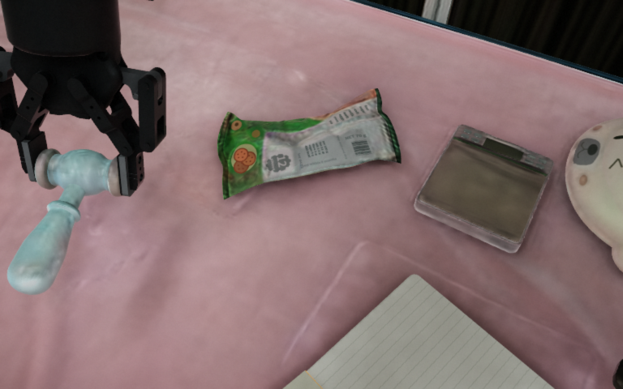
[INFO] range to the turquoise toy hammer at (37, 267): 40 cm
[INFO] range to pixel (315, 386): 44 cm
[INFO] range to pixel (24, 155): 45 cm
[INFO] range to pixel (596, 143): 60 cm
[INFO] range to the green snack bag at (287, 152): 58 cm
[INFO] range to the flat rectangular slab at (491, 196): 57 cm
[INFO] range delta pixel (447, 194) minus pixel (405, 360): 11 cm
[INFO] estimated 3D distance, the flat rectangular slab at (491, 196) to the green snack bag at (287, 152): 21 cm
